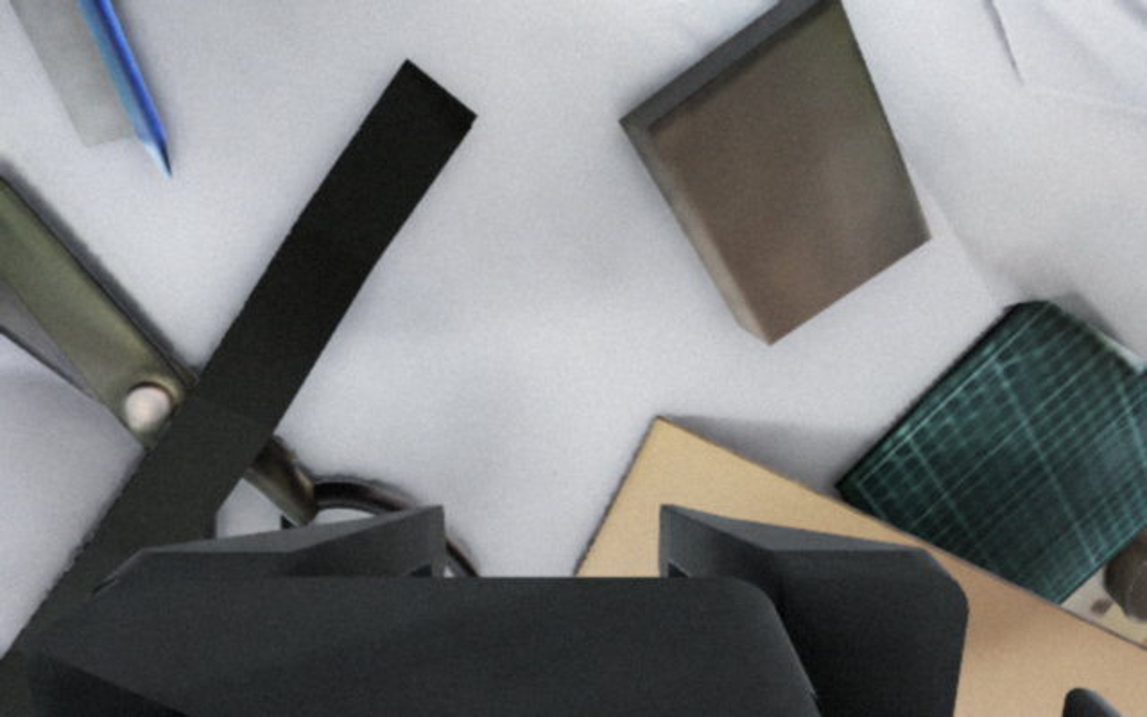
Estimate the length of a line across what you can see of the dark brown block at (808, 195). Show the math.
Actual span: about 9.4 cm
Endpoints: (720, 44), (861, 284)
Span in the image = sqrt((861 - 720)^2 + (284 - 44)^2) = 278 px
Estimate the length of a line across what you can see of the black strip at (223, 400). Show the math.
Actual span: about 2.5 cm
Endpoints: (195, 381), (272, 433)
Span in the image = sqrt((272 - 195)^2 + (433 - 381)^2) = 93 px
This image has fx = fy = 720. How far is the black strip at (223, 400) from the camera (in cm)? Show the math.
Distance = focal length * actual span / span in the image = 720 * 2.5 / 93 = 19.4 cm
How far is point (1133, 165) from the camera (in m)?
0.26
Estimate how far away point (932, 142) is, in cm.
26.0
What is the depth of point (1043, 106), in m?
0.25
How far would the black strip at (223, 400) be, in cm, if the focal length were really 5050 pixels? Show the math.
Distance = focal length * actual span / span in the image = 5050 * 2.5 / 93 = 135.8 cm
